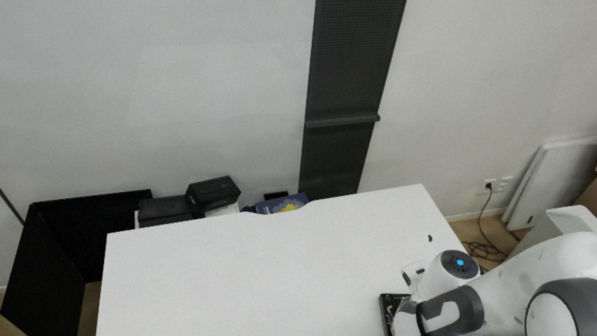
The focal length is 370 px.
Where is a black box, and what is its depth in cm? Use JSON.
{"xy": [202, 195], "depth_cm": 146.4}
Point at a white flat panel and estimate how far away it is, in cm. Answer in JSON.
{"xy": [521, 187], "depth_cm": 218.3}
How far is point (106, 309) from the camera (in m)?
1.085
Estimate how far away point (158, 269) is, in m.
1.187
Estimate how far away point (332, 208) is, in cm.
140.9
